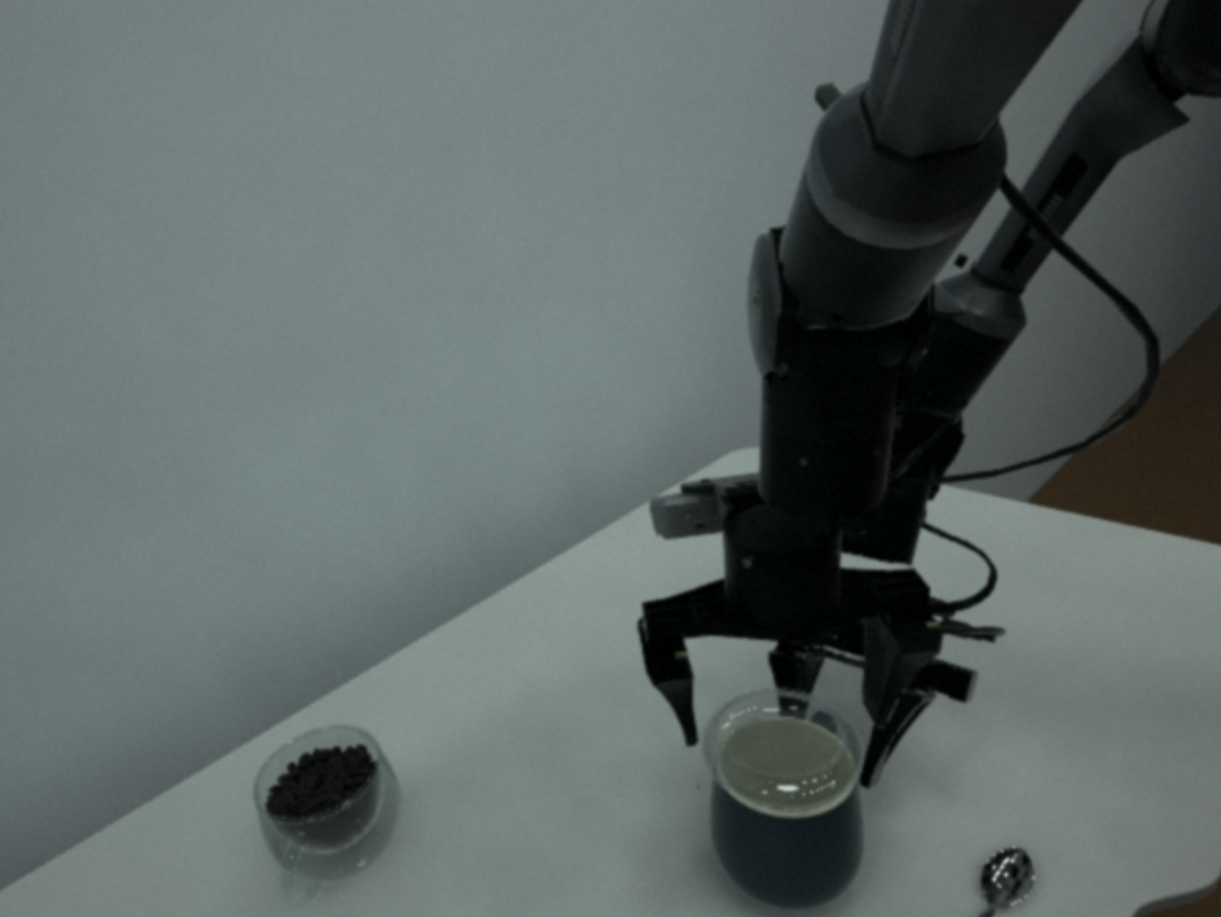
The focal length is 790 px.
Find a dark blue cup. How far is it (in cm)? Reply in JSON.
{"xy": [770, 839], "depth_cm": 44.7}
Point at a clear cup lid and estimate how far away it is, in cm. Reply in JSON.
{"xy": [801, 770], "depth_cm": 46.0}
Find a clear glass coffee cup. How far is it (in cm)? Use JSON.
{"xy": [362, 821], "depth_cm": 52.3}
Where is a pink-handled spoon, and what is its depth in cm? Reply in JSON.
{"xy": [1015, 864], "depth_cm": 47.6}
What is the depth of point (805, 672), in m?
0.55
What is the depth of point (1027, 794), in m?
0.53
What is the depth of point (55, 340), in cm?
57.4
